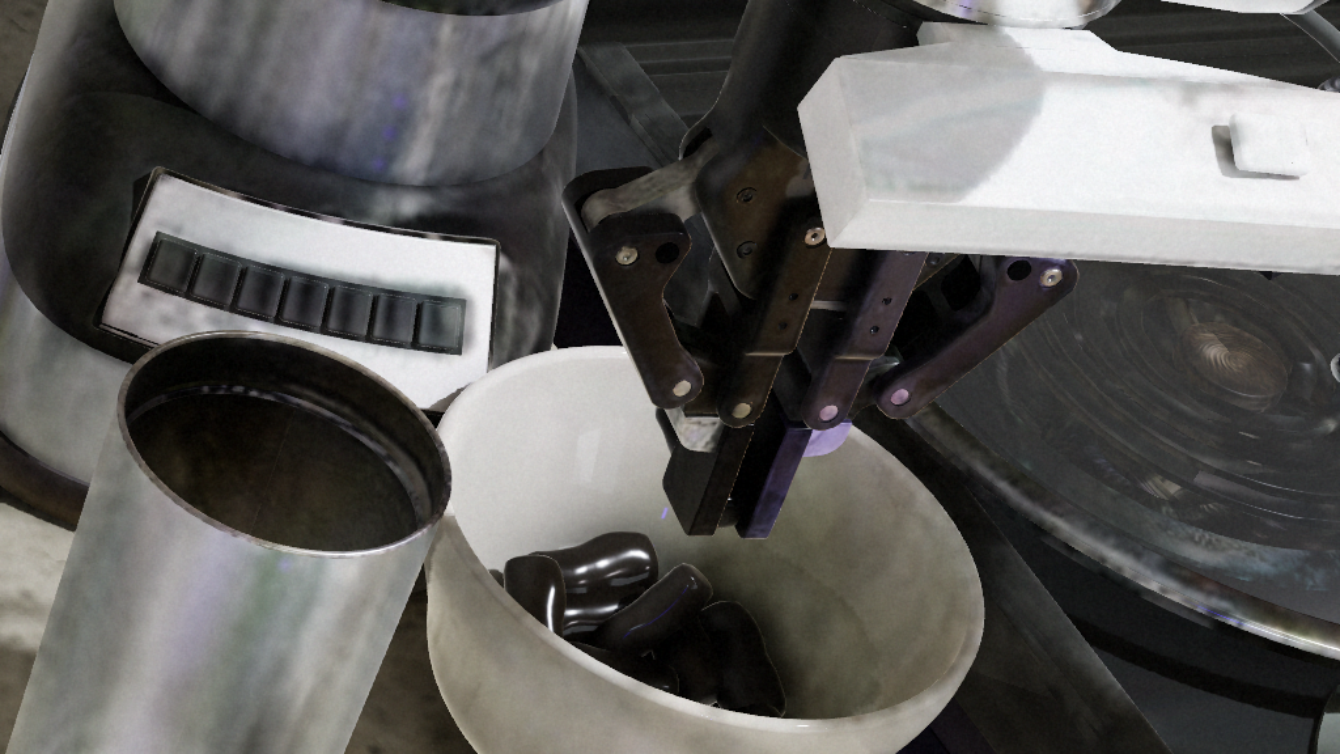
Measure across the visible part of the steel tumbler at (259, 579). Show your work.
Real size ≈ 7.7 cm
Opposite edges: (78, 523), (397, 623)
Size in the image = √((397 − 78)² + (623 − 523)²) = 334 px
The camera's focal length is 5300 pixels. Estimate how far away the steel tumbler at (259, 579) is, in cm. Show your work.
Distance = focal length × real size ÷ size in the image = 5300 × 7.7 ÷ 334 = 122.2 cm
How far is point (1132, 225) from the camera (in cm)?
116.2
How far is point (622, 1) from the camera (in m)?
1.629
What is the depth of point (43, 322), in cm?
144.5
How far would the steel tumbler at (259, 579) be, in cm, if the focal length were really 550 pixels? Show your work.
Distance = focal length × real size ÷ size in the image = 550 × 7.7 ÷ 334 = 12.7 cm
